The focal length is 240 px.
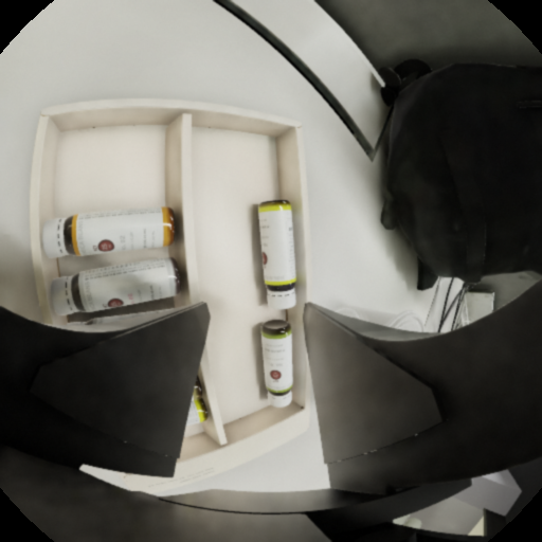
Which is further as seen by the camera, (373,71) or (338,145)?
(373,71)

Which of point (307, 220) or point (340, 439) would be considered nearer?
point (340, 439)

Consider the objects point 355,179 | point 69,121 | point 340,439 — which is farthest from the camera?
point 355,179

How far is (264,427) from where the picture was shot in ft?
0.59

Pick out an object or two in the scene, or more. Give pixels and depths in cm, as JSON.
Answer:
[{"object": "black backpack", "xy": [463, 165], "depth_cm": 18.8}, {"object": "white bottle", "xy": [108, 223], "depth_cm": 10.3}]

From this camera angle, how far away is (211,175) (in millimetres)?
153

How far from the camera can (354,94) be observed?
0.741ft

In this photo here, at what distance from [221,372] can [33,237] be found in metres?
0.16

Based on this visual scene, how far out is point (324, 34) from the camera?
0.19m

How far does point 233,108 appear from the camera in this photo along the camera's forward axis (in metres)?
0.13

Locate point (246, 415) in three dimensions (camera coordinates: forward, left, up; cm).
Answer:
(19.5, 2.3, -13.5)

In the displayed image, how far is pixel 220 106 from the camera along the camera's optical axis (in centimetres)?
12.3

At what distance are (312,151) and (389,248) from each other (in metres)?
0.17

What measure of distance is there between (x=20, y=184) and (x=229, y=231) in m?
0.15

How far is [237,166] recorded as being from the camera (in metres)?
0.16

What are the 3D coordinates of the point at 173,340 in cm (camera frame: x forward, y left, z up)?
(7.0, 3.2, -2.2)

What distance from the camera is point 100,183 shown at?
0.11 m

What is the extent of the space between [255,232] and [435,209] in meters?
0.22
